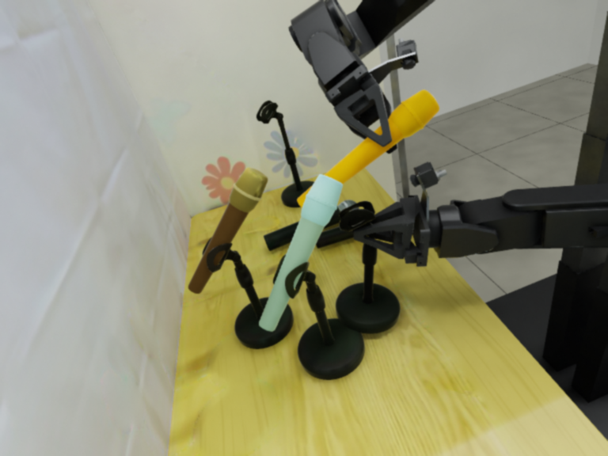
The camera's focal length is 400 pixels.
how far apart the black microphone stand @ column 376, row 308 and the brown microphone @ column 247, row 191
28.8 cm.

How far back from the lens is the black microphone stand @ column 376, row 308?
66.0 cm.

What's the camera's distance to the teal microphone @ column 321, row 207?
50.5 cm.

